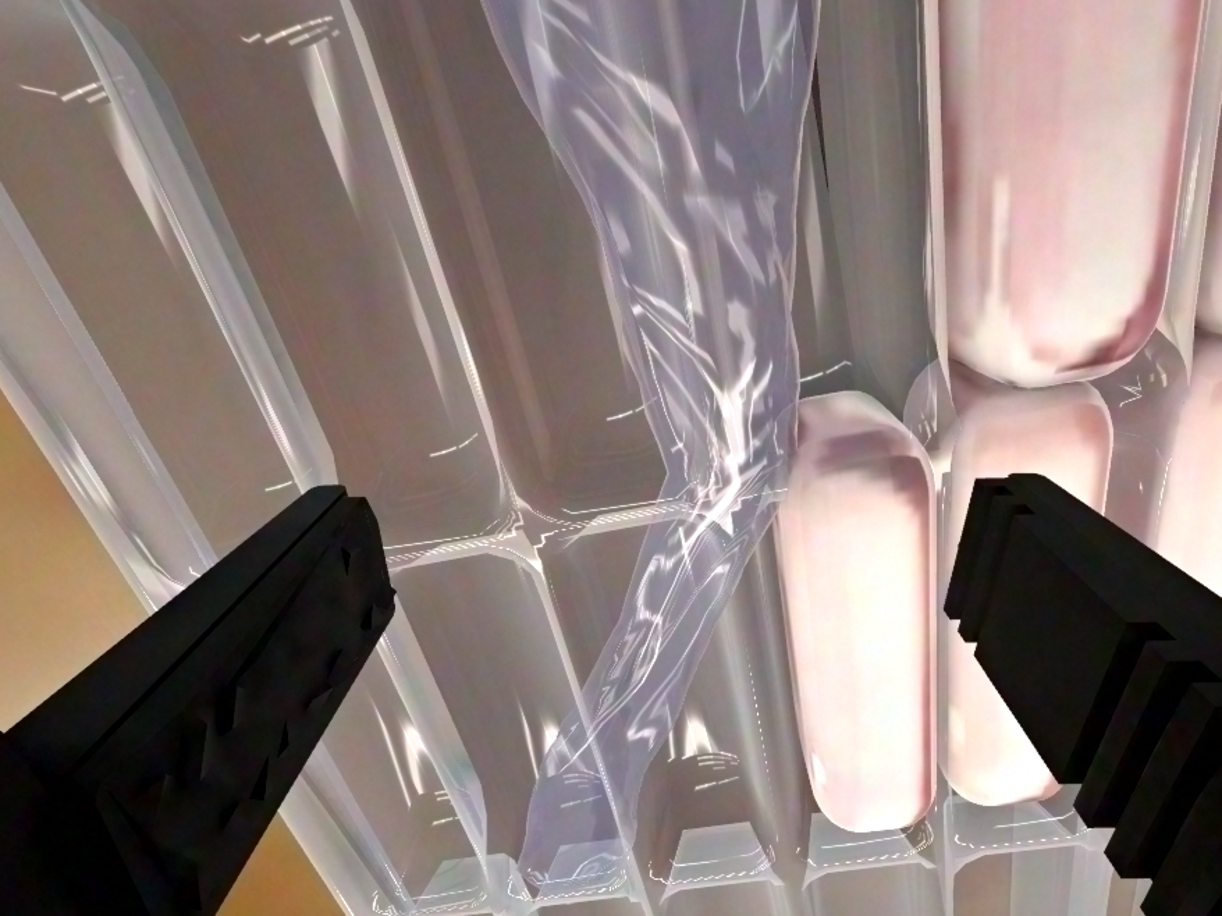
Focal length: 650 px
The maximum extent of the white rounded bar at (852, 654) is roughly 4.1 inches.
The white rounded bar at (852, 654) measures 1.3 inches across.
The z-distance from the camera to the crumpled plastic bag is 3.9 inches.
